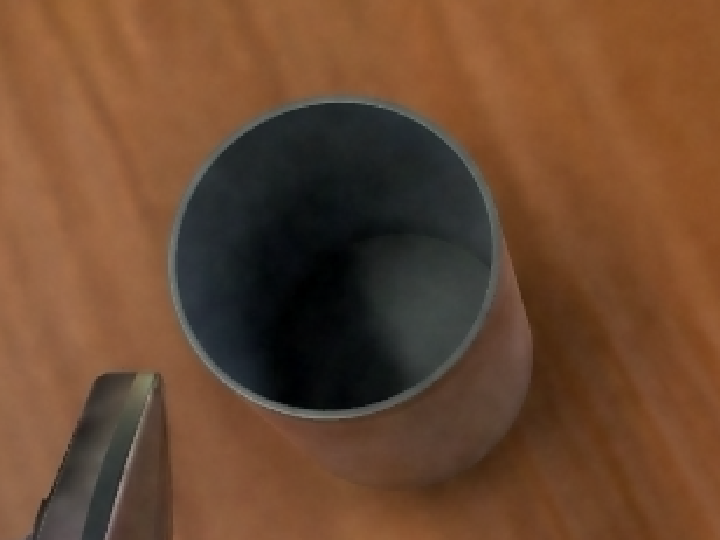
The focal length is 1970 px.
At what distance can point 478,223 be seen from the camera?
28.8 centimetres

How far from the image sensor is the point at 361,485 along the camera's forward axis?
1.013 ft

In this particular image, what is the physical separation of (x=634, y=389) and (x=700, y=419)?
1.1 cm

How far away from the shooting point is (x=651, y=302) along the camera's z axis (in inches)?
12.27

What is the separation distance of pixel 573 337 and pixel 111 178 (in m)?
0.082

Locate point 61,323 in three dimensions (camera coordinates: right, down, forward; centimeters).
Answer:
(-4.9, 0.9, 32.6)

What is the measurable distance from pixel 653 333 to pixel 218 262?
74mm

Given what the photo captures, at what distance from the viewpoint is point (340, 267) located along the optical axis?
12.57 inches

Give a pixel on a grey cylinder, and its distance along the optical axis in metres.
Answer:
(391,225), 0.315 metres

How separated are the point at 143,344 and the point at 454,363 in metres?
0.087

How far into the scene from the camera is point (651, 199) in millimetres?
316

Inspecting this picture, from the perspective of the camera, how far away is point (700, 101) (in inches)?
12.56

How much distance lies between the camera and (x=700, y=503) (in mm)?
302

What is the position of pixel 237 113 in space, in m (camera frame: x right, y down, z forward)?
(-0.020, -0.026, 0.331)

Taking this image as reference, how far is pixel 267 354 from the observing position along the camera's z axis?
12.33 inches
